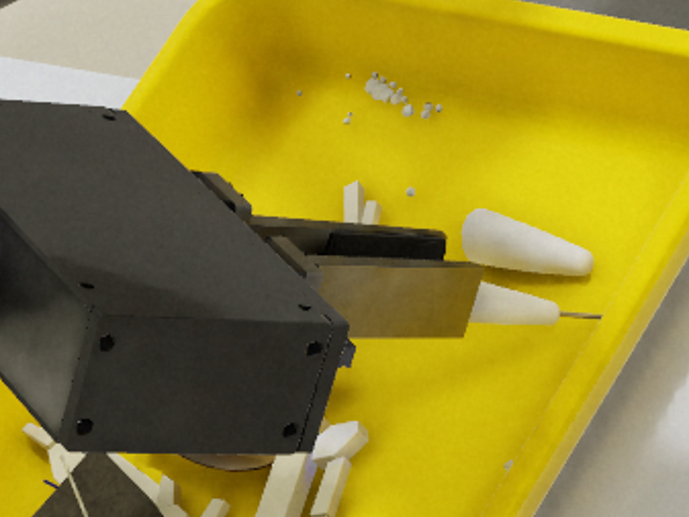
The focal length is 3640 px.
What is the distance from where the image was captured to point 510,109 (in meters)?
1.28

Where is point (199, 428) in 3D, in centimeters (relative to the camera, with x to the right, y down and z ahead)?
(-4.2, 4.9, 104.9)

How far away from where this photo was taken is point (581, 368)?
1.13m

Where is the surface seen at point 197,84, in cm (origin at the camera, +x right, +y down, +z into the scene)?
(-5.4, -6.4, 134.7)

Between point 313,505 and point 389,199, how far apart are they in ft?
0.43

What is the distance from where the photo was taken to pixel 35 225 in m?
1.06

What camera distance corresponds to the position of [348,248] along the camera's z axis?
1157 mm

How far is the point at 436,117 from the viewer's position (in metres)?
1.30

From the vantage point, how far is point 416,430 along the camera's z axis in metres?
1.21

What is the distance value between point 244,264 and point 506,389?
153 mm

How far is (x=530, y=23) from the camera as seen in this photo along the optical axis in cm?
124.4

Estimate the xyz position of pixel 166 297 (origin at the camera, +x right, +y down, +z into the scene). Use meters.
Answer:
(-0.051, 0.011, 1.039)

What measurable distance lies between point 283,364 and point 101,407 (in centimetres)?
5.8

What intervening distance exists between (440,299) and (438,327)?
11mm

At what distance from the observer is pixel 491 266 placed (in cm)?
124.0

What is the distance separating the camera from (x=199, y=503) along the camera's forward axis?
1.25 meters

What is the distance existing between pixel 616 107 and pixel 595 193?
0.099 ft

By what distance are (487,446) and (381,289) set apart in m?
0.08
